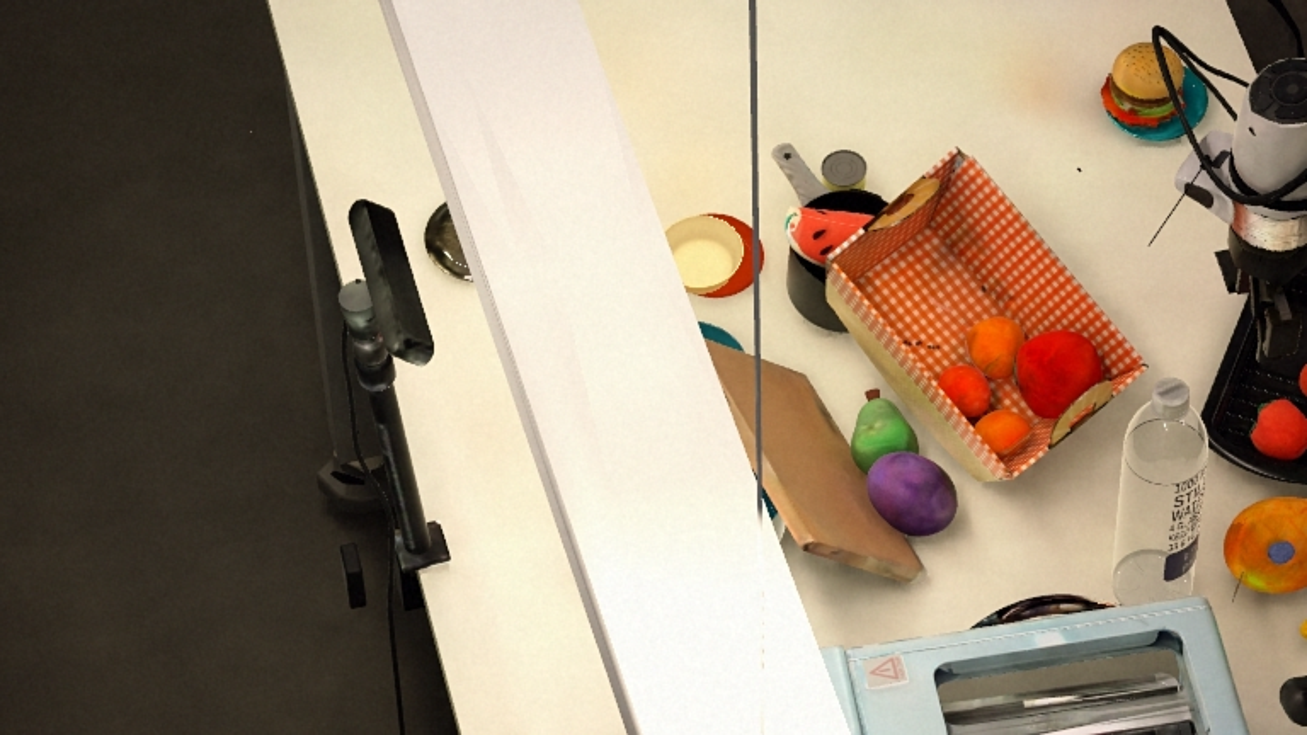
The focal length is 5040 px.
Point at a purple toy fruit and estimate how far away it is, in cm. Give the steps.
Position in the image: (928, 499)
Endpoints: (879, 459), (946, 527)
Span in pixels = √((946 − 879)² + (527 − 459)²) = 95 px
Real span ≈ 8.6 cm
Depth = focal length × real span ÷ span in pixels = 5040 × 8.6 ÷ 95 = 456.3 cm
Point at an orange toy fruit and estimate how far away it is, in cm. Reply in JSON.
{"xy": [994, 358], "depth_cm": 456.9}
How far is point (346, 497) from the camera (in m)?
5.455
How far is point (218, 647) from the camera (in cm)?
541.5
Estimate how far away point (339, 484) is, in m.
5.464
